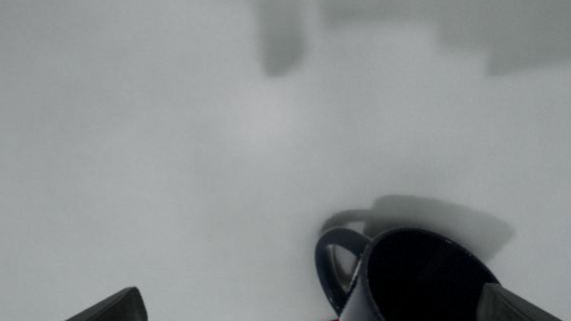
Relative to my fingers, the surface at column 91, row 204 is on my left.
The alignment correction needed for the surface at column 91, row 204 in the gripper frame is 14.1 centimetres to the left and 3.9 centimetres down.
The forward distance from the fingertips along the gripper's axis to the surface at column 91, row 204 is 12.4 centimetres.
